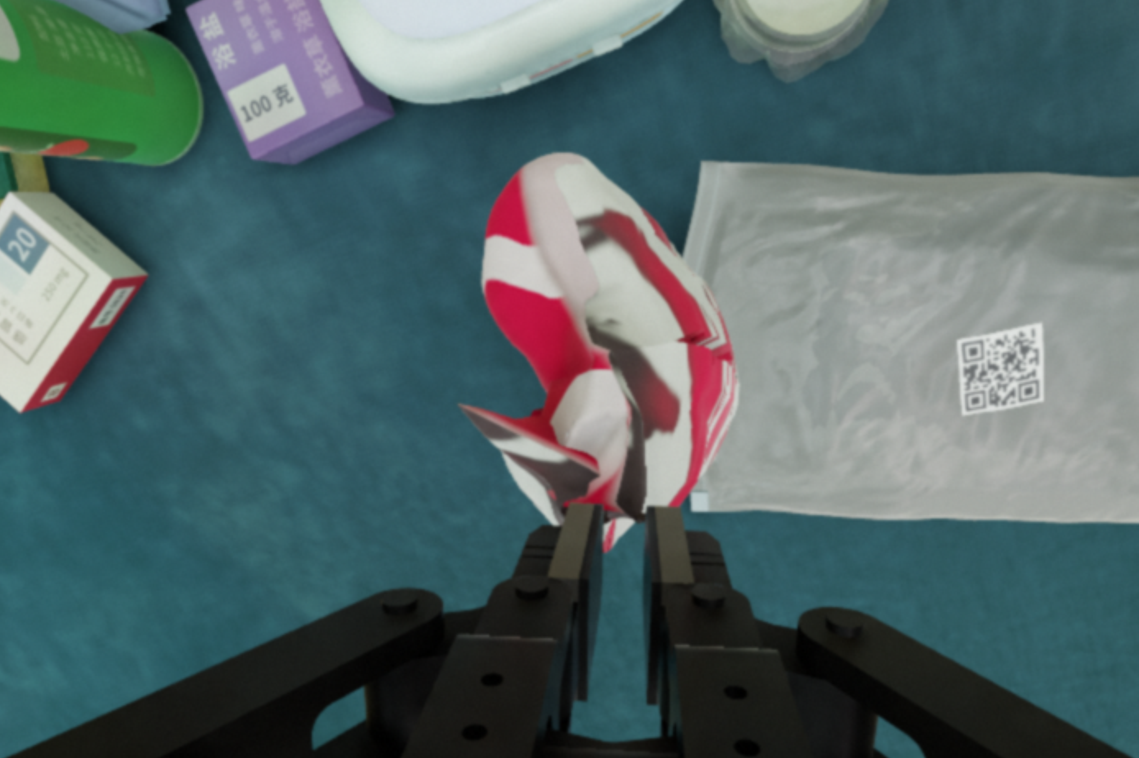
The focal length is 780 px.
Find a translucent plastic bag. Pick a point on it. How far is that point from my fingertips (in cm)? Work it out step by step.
Where the fingertips would meet: pixel (623, 565), depth ≈ 15.2 cm
Translucent plastic bag: pixel (1120, 358), depth ≈ 34.8 cm
Forward = object depth - fingertip depth = 34.8 - 15.2 = 19.6 cm
Right of the fingertips ≈ 23.4 cm
Down from the fingertips ≈ -6.3 cm
Distance = sqrt(forward^2 + right^2 + down^2) = sqrt(19.6^2 + 23.4^2 + (-6.3)^2) = 31.2 cm
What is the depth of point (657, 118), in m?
0.40
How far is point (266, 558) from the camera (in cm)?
50.0
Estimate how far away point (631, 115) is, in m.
0.40
